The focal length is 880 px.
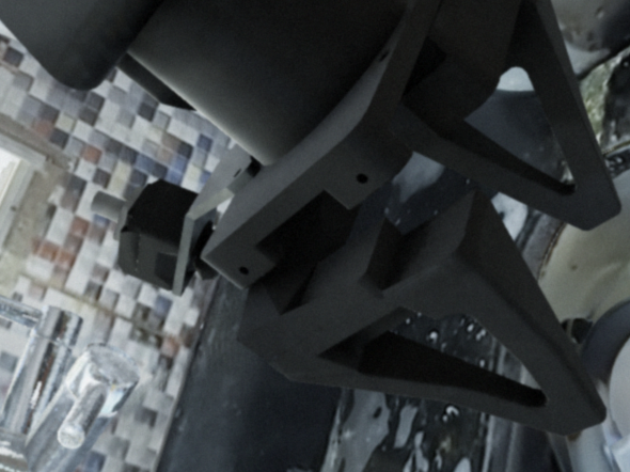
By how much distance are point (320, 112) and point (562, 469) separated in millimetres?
355

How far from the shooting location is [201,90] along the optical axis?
208 mm

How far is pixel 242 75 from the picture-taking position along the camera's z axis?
7.90 inches

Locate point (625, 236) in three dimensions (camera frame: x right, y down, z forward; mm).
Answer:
(185, 0, 531)

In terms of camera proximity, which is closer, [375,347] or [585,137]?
[375,347]

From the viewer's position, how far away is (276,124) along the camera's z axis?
20.7cm

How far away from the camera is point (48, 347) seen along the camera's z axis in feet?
1.366

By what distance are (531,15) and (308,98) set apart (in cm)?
8.2

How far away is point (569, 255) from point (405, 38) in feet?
1.179

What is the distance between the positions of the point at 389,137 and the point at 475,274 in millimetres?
32

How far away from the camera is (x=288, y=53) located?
19.8 centimetres

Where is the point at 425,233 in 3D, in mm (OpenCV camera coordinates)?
(24, -1, 190)

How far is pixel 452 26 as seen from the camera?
0.691 ft

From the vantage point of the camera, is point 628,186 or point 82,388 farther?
point 628,186

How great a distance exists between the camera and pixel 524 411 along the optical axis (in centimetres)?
22.3

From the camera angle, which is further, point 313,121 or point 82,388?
point 82,388

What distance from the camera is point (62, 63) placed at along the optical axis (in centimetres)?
20.3
